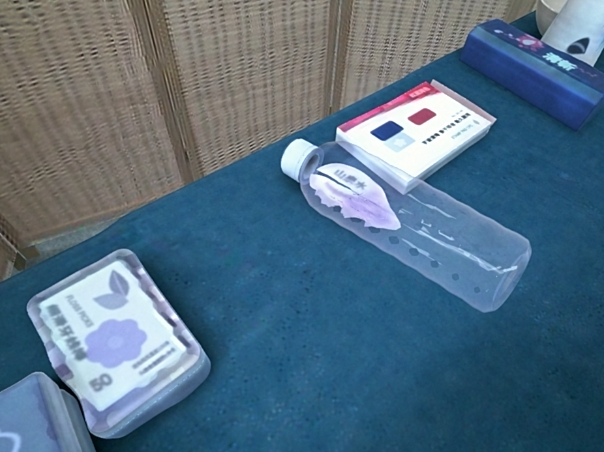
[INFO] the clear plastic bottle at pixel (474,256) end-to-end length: 157 mm.
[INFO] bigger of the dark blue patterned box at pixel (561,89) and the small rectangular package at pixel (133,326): The dark blue patterned box.
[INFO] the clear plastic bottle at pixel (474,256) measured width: 54 mm.
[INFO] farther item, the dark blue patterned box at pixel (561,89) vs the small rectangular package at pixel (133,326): The dark blue patterned box.
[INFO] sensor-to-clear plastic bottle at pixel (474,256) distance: 227 mm.
